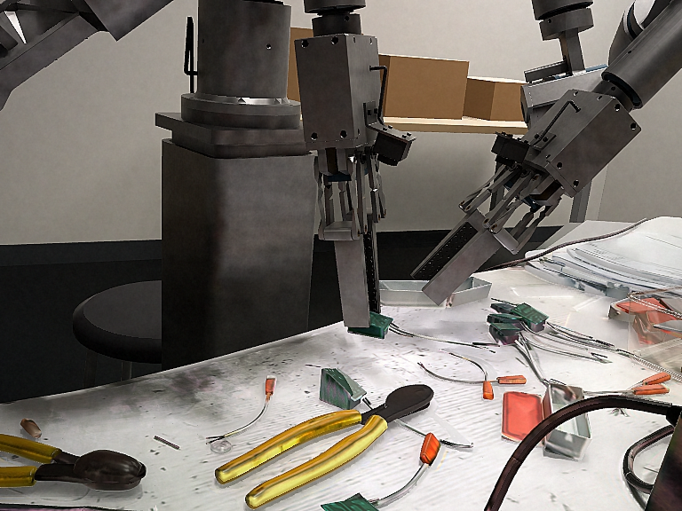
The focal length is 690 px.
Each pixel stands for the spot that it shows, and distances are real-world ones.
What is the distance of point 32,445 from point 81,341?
2.946 feet

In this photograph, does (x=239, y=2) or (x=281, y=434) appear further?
(x=239, y=2)

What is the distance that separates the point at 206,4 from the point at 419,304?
384 millimetres

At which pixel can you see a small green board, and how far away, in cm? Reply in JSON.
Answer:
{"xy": [349, 393], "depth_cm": 51.8}

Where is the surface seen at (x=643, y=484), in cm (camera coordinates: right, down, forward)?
(19.2, 14.5, 44.0)

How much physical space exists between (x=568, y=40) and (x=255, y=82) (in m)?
0.42

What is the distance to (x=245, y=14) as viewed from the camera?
2.341 ft

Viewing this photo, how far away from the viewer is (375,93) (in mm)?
556

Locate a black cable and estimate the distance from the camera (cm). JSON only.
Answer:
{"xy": [639, 402], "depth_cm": 31.2}

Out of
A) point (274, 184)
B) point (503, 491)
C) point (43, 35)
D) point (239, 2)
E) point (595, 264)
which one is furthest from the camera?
point (595, 264)

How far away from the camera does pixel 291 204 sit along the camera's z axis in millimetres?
784

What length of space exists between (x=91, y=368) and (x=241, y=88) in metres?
0.78

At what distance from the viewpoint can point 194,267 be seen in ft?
2.55

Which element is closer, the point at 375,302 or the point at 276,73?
the point at 375,302

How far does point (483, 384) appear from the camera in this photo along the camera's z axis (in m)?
0.57

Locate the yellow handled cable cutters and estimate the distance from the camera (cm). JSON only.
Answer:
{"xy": [421, 393], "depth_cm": 53.7}

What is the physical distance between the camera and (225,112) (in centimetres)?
72.6

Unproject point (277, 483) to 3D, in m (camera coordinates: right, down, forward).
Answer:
(-0.038, 0.136, 0.414)

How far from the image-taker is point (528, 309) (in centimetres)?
71.2

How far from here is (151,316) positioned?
1.34 meters
